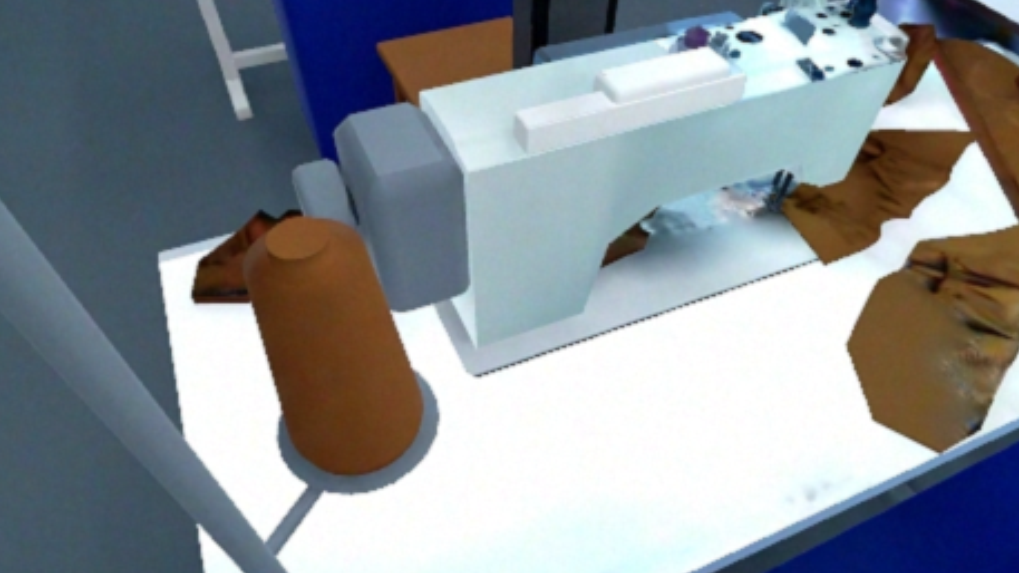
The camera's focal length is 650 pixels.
The width across the thread cone works out to 5.0 cm.
Going straight from the thread cone located at column 344, row 315 to the sewing machine located at column 603, row 121 covers 31.3 cm.
Depth-wise, of the flat brown fabric panel located at column 1006, row 119 and the sewing machine located at column 603, row 121, the nearer is the sewing machine.
